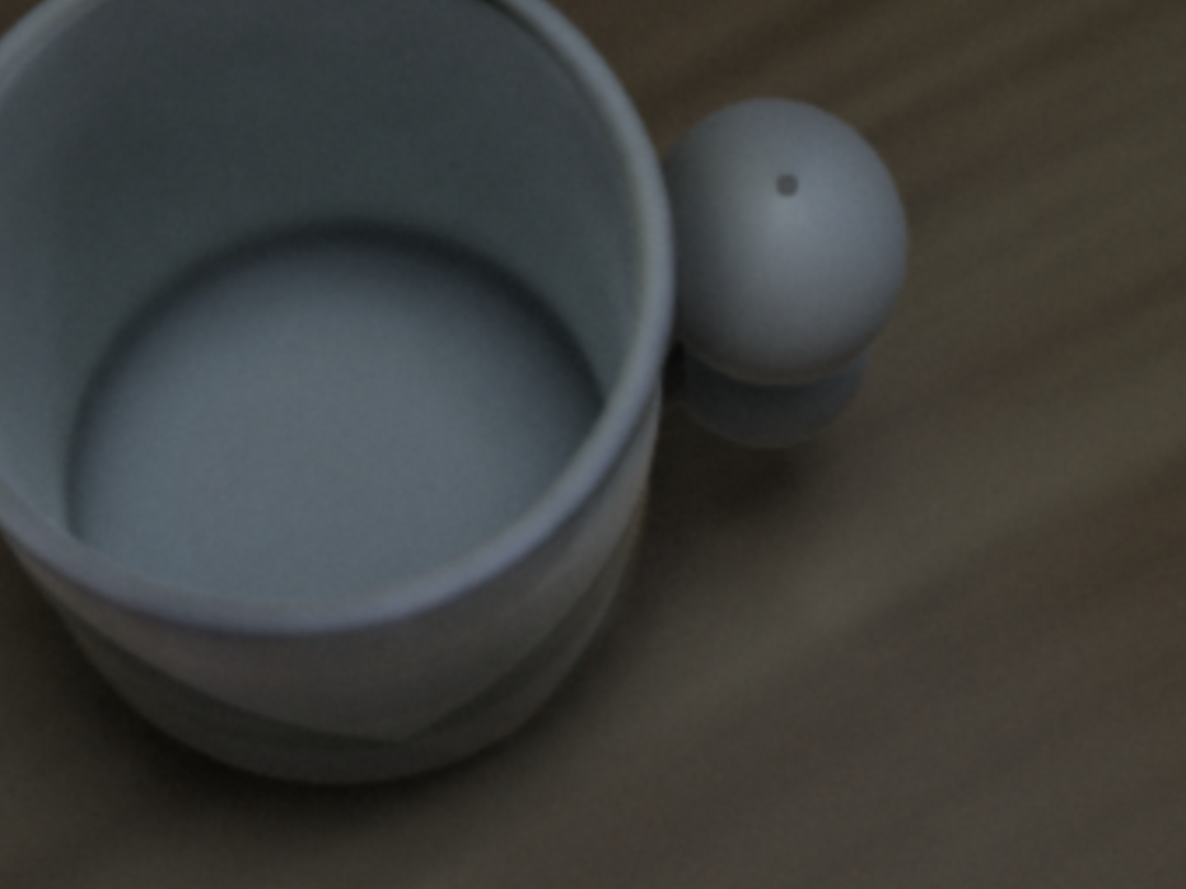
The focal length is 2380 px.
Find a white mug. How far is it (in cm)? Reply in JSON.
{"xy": [257, 250], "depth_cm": 36.6}
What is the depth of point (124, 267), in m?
0.34
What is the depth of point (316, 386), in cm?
36.2
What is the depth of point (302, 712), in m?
0.30
